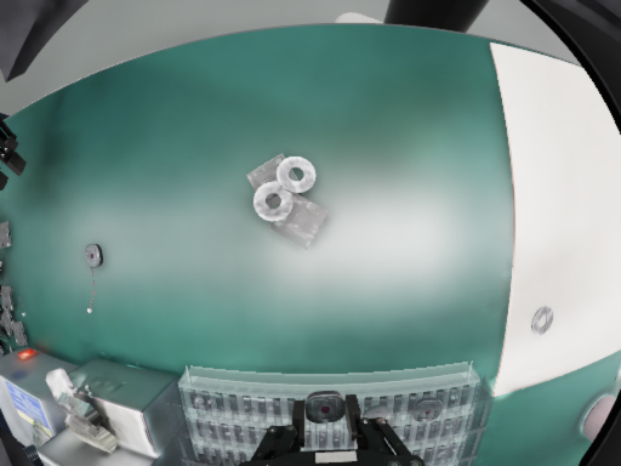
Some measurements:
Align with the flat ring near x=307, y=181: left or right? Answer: left
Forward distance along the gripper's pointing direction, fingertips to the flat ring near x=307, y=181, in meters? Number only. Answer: 0.090
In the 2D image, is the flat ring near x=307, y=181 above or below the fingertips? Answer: above
